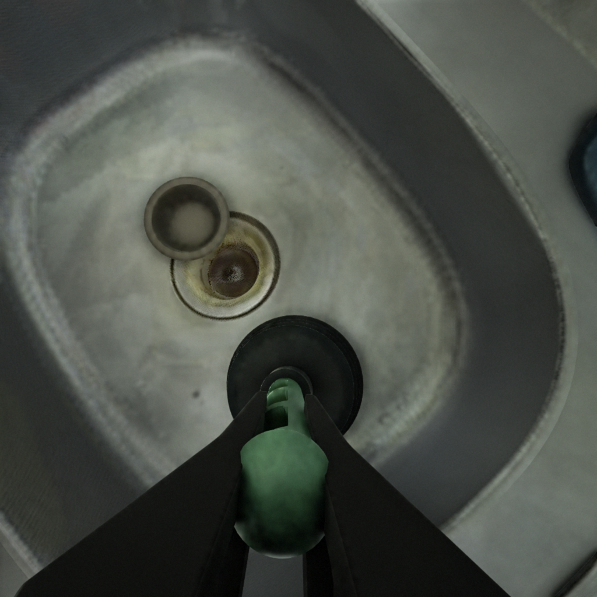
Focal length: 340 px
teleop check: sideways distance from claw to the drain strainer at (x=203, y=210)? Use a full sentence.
Laterally, the drain strainer lies away from the gripper tips by 7.8 cm to the left.
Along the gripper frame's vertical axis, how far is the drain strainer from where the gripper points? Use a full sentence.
In the gripper's own frame, the drain strainer's up/down displacement from the approach line is 2.8 cm up.
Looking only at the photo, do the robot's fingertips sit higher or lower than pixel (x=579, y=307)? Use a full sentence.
The robot's fingertips are lower in the photo.
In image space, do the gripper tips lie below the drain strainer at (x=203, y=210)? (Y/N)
Y.
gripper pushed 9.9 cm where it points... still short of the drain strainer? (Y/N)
Y.
